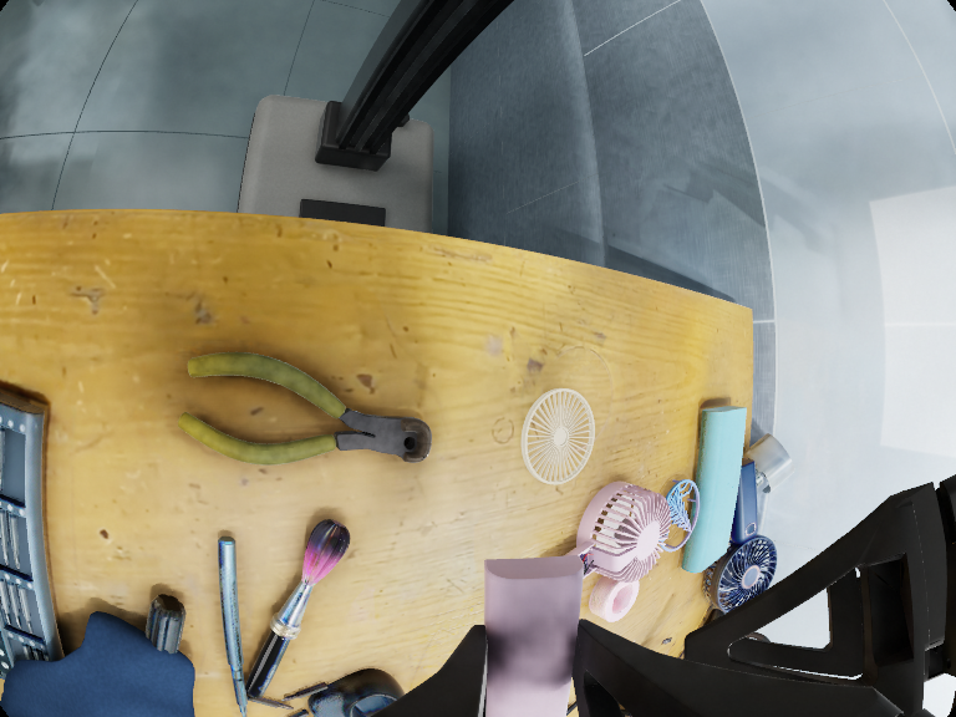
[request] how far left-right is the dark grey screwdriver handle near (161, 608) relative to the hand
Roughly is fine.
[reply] left 15 centimeters
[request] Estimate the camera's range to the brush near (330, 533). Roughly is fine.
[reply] approximately 16 centimeters
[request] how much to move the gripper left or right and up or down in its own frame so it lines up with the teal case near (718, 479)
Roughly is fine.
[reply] right 22 centimeters / down 4 centimeters
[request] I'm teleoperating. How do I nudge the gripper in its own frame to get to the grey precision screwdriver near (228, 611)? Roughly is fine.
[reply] left 13 centimeters / down 4 centimeters / forward 5 centimeters
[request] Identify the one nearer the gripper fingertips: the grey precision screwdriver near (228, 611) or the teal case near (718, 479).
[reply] the grey precision screwdriver
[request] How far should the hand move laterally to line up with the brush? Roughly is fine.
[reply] left 8 centimeters
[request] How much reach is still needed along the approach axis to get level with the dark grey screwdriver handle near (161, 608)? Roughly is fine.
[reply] approximately 3 centimeters
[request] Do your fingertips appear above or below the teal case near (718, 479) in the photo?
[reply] below
